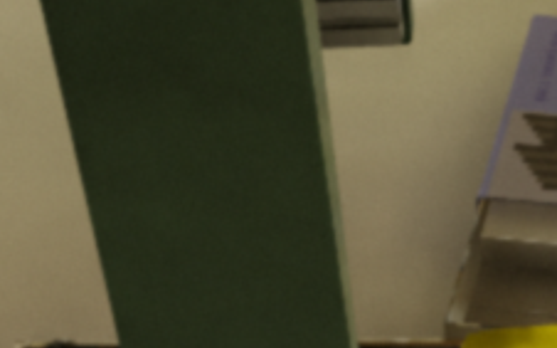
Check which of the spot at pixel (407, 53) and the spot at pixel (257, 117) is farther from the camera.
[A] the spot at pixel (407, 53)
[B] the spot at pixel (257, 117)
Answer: A
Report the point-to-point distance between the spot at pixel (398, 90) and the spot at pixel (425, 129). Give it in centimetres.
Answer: 1.2 centimeters
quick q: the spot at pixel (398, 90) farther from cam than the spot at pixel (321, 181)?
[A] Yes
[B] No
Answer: A
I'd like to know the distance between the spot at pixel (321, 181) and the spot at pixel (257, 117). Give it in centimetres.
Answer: 0.9 centimeters
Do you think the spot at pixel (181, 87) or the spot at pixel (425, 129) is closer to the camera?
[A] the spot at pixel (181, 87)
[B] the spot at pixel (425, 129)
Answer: A
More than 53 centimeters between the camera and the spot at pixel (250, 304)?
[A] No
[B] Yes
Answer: A
